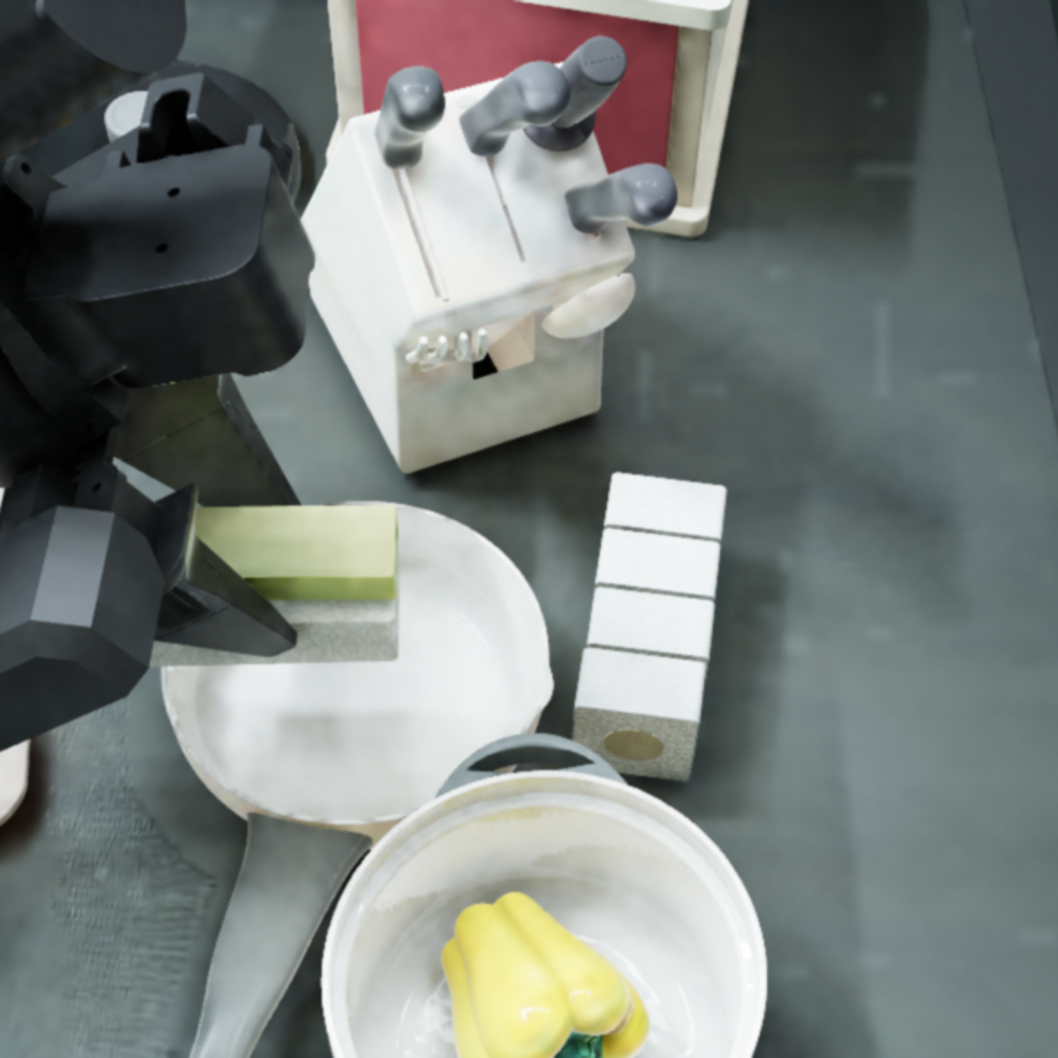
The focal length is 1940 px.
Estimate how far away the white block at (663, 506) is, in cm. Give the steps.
Actual size ≈ 3.7 cm
Opposite edges: (608, 500), (724, 514)
Size in the image = sqrt((724 - 608)^2 + (514 - 500)^2) = 117 px
Distance from the camera = focal length * actual size / size in the image = 1940 * 3.7 / 117 = 61.4 cm
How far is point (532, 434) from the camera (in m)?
0.68
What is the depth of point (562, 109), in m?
0.54
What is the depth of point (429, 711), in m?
0.61
